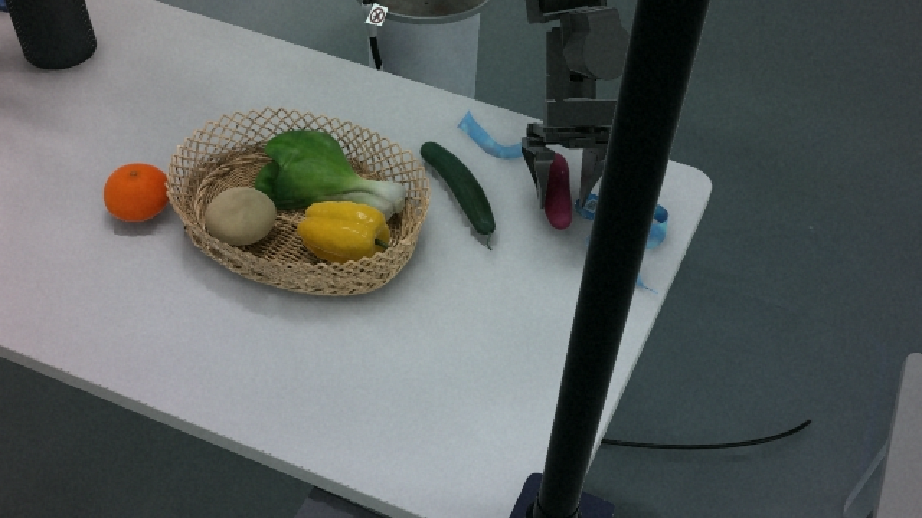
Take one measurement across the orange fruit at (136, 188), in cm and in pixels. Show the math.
Actual span: about 6.9 cm
Opposite edges: (136, 162), (136, 221)
Apparent span = 221 - 162 = 59 px
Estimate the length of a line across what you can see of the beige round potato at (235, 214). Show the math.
Actual span: about 7.2 cm
Opposite edges: (212, 202), (269, 231)
Apparent span = sqrt((269 - 212)^2 + (231 - 202)^2) = 64 px
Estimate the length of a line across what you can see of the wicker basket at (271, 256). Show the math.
Actual span: about 29.8 cm
Opposite edges: (168, 167), (419, 230)
Apparent span = sqrt((419 - 168)^2 + (230 - 167)^2) = 259 px
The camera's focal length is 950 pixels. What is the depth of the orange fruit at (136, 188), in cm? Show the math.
Depth = focal length * actual span / apparent span = 950 * 6.9 / 59 = 111.1 cm
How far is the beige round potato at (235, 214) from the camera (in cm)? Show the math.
Depth = focal length * actual span / apparent span = 950 * 7.2 / 64 = 106.9 cm
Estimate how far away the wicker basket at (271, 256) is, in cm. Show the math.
Depth = focal length * actual span / apparent span = 950 * 29.8 / 259 = 109.3 cm
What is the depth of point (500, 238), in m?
1.11
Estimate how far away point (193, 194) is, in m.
1.12
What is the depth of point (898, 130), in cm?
247.1
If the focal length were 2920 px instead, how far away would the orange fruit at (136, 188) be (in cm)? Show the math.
Depth = focal length * actual span / apparent span = 2920 * 6.9 / 59 = 341.5 cm
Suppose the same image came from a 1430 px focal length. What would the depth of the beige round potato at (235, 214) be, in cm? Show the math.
Depth = focal length * actual span / apparent span = 1430 * 7.2 / 64 = 160.9 cm
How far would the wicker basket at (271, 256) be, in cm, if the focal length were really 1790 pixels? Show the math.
Depth = focal length * actual span / apparent span = 1790 * 29.8 / 259 = 206.0 cm
